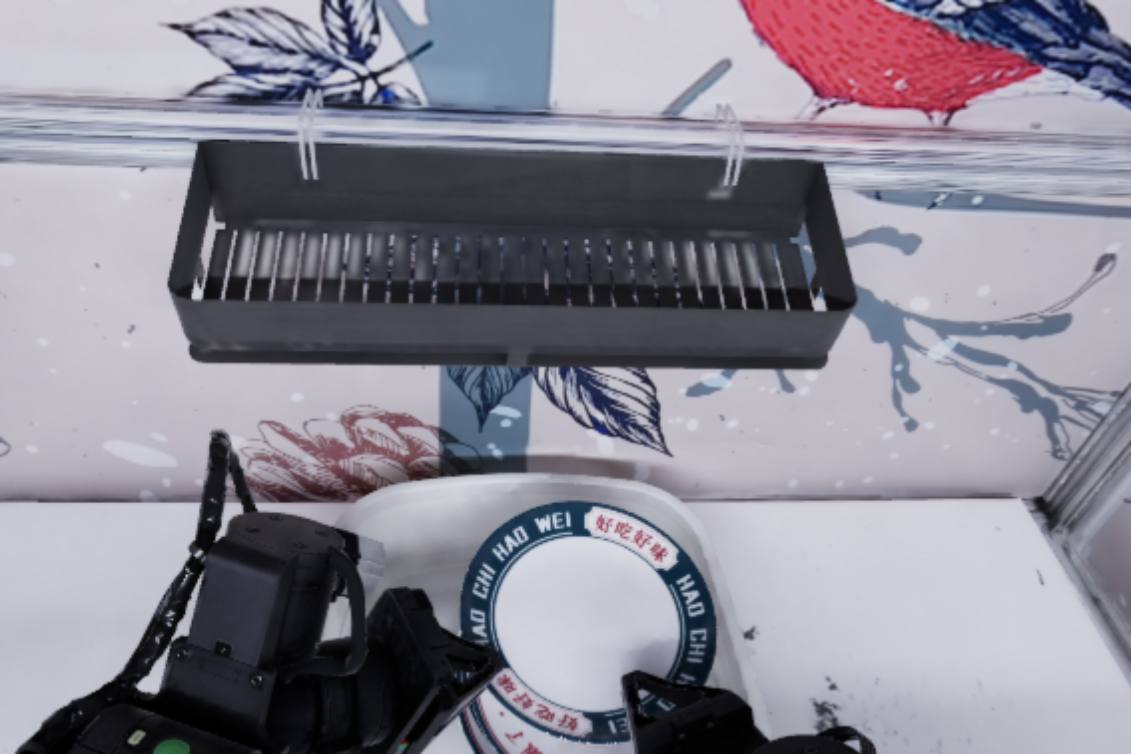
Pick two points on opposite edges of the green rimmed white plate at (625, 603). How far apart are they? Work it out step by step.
Physical size ≈ 17.6 cm
Edges: (490, 692), (680, 544)
Size in the image = √((680 - 490)² + (692 - 544)²) = 241 px
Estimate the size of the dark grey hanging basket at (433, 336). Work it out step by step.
Physical size ≈ 41.8 cm
Edges: (173, 250), (851, 269)
Size in the image = √((851 - 173)² + (269 - 250)²) = 678 px
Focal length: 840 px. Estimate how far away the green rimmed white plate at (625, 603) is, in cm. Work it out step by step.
Distance = focal length · physical size / size in the image = 840 · 17.6 / 241 = 61.3 cm
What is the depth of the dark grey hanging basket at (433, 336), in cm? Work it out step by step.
Distance = focal length · physical size / size in the image = 840 · 41.8 / 678 = 51.8 cm
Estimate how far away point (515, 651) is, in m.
0.569
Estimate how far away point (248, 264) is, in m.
0.531
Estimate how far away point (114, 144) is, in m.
0.535
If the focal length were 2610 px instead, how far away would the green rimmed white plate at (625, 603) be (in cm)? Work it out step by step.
Distance = focal length · physical size / size in the image = 2610 · 17.6 / 241 = 190.6 cm
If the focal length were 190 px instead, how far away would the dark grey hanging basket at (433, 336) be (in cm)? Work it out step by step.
Distance = focal length · physical size / size in the image = 190 · 41.8 / 678 = 11.7 cm
